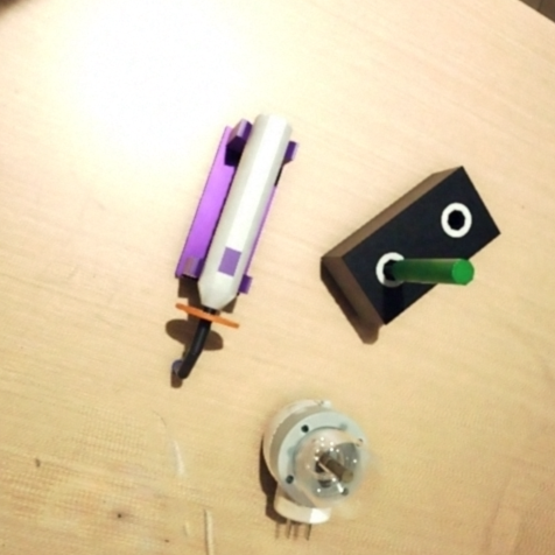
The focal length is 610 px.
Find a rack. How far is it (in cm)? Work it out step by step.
Position in the image: (437, 210)
Edge pixels: (346, 296), (480, 196)
Apparent span = √((480 − 346)² + (296 − 196)²) = 167 px
True span ≈ 10.2 cm
Depth = focal length × true span / apparent span = 610 × 10.2 / 167 = 37.3 cm
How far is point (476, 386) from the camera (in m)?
0.431
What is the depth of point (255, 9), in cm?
36.1
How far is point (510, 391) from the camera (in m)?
0.440
